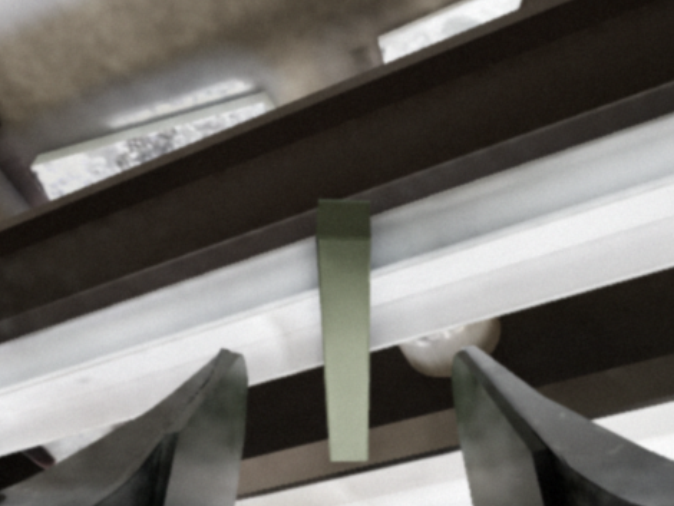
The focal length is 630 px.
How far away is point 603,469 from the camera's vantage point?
0.247 ft

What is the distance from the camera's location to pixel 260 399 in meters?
0.304

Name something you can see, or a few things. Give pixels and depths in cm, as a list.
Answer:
- grey-green rectangular bar (346, 387): 16.6 cm

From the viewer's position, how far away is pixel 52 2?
0.317 meters

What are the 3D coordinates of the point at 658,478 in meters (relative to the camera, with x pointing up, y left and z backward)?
(-0.026, -0.037, -0.071)

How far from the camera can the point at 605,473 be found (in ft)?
0.242

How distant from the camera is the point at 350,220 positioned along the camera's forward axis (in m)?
0.138

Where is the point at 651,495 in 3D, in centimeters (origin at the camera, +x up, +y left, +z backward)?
(-2.5, -3.2, -6.4)

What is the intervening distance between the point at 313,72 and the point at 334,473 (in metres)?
0.207

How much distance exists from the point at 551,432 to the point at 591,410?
135 millimetres

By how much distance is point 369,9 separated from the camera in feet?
1.034

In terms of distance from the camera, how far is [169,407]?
0.347ft

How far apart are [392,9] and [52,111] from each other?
7.77 inches

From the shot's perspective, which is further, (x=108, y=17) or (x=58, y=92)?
(x=58, y=92)

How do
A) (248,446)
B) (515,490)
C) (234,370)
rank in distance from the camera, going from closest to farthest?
(515,490)
(234,370)
(248,446)

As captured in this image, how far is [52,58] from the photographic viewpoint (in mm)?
336

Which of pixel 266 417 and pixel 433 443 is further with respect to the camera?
pixel 266 417

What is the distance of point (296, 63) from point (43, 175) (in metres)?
0.161
